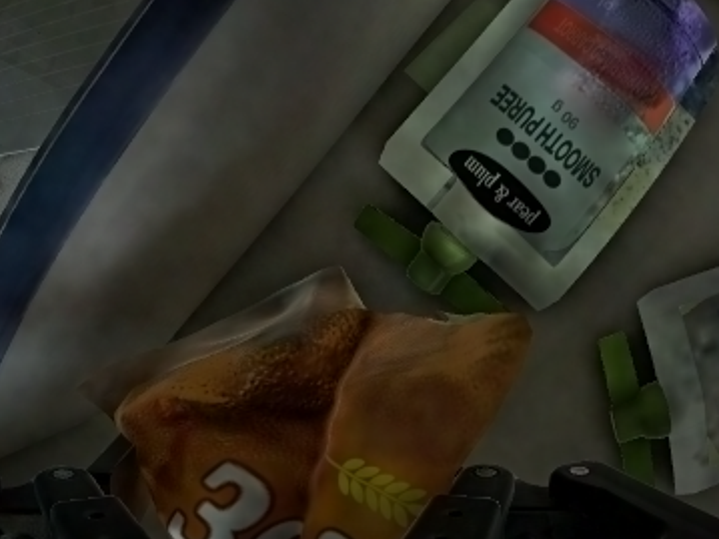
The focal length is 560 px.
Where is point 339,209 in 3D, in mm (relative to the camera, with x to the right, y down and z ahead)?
(-7, -22, 204)

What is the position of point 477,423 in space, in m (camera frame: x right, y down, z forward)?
(0.020, 0.026, 0.091)

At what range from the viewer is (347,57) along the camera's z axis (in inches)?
6.63

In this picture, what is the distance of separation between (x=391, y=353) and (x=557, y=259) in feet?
0.293

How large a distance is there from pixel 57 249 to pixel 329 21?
0.316 feet

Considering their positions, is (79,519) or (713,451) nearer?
(79,519)

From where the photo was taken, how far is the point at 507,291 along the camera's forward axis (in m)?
0.195

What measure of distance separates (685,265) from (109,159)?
0.192m

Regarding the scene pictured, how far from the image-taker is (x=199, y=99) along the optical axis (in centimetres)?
12.6

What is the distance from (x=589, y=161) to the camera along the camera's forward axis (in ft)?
0.551

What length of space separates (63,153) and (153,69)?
26mm

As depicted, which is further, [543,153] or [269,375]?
[543,153]

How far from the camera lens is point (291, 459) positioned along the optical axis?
0.413 feet

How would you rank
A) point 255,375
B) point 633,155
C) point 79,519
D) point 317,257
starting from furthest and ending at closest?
point 317,257
point 633,155
point 255,375
point 79,519

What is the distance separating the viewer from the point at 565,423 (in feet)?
0.630

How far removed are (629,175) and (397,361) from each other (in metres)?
0.114

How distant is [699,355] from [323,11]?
0.168m

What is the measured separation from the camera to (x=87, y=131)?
0.102 meters

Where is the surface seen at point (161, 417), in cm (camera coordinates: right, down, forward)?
(-4.5, 3.6, 12.3)

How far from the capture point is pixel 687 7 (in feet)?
0.472

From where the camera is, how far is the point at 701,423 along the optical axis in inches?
6.78

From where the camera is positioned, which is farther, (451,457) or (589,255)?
(589,255)

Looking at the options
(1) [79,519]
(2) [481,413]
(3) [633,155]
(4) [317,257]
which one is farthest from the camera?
(4) [317,257]
